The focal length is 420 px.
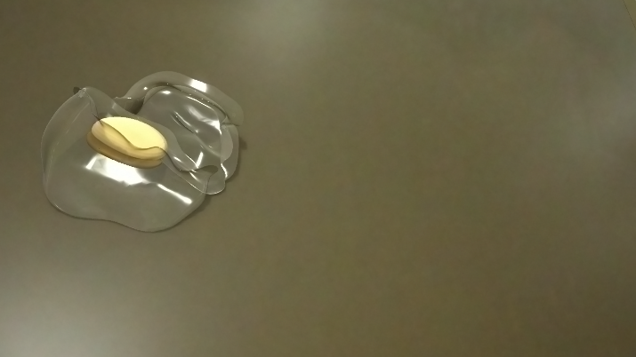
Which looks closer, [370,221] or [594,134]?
[370,221]

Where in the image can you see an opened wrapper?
(161, 177)

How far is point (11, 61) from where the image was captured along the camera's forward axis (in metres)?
0.158

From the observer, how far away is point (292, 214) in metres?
0.157

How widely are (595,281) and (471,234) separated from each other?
6.2 centimetres

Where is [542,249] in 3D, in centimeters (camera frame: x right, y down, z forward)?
(10.0, 3.2, 18.8)

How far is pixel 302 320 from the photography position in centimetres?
13.5

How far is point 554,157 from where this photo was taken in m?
0.234

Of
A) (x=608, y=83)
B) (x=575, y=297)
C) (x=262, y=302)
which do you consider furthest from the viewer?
(x=608, y=83)

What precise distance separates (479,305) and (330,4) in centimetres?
18.9

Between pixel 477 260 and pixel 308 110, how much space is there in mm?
98

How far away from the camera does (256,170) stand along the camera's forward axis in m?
0.164

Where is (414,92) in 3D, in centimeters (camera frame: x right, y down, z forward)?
(5.2, -4.7, 22.8)

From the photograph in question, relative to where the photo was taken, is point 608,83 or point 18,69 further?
point 608,83

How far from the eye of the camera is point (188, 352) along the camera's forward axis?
0.390 feet

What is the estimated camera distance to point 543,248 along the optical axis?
0.188m

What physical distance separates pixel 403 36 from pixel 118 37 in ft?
0.531

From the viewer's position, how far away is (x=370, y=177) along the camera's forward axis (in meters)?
0.181
